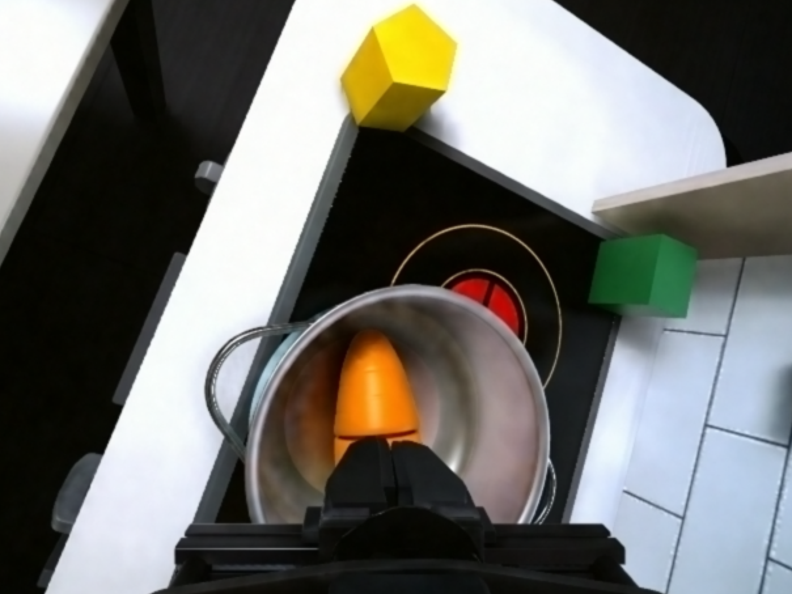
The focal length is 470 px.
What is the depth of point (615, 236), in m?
0.280
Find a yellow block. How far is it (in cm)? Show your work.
Location: (398, 72)
Edge pixels: (354, 116), (439, 26)
Size in the image = √((439 - 354)² + (116 - 26)²) = 124 px
Actual size ≈ 5.2 cm
Depth = focal length · actual size / size in the image = 470 · 5.2 / 124 = 19.7 cm
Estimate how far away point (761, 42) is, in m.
1.197
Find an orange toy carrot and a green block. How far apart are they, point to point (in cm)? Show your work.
Orange toy carrot: at (381, 414), depth ≈ 18.8 cm
Green block: at (634, 262), depth ≈ 25.0 cm
Difference in the image plane ≈ 14.9 cm
Depth difference = 25.0 - 18.8 = 6.2 cm
Distance = √(difference in the image plane² + depth difference²) = √(14.9² + 6.2²) = 16.1 cm
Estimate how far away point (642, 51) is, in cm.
106.0
